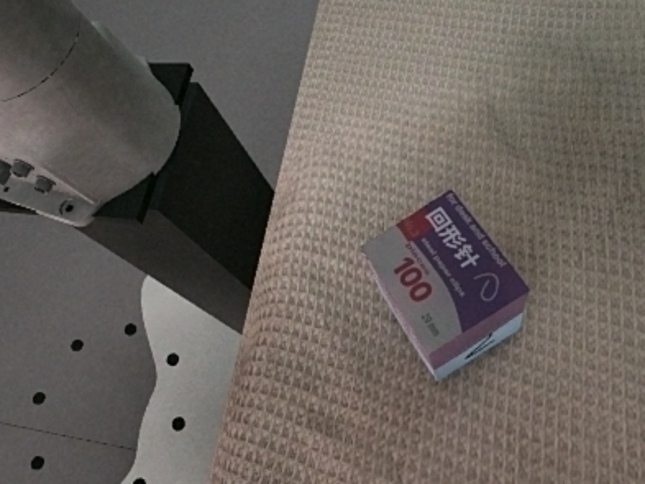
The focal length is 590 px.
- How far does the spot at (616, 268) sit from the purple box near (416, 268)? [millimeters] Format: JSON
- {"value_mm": 175}
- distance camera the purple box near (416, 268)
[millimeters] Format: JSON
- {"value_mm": 337}
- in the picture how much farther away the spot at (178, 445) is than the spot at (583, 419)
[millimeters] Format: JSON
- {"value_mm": 698}
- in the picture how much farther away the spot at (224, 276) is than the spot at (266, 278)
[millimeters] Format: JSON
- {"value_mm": 235}
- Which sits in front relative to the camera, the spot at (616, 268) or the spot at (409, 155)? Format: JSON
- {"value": "spot at (616, 268)"}
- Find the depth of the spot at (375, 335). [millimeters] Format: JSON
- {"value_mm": 445}
